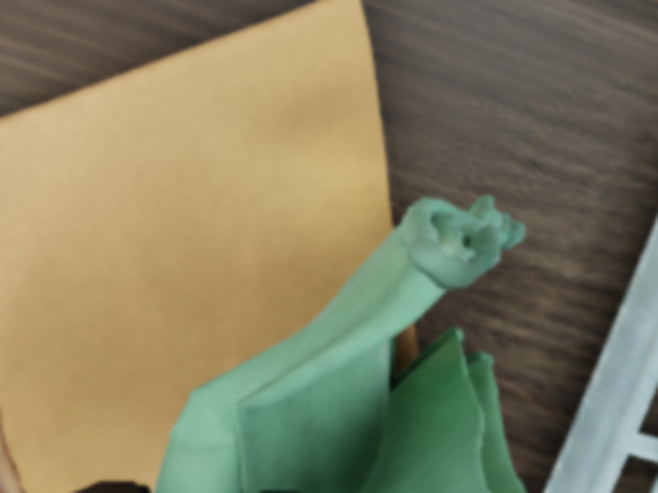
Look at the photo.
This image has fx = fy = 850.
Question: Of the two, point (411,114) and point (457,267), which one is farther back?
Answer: Point (411,114)

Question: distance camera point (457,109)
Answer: 20.5 cm

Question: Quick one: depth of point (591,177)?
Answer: 22.0 cm

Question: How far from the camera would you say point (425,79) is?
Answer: 20.0 cm

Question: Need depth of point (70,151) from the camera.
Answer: 17.3 cm

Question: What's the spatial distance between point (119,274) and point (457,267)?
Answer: 10.4 cm

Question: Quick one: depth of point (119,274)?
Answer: 18.3 cm

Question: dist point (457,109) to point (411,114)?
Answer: 1.1 cm

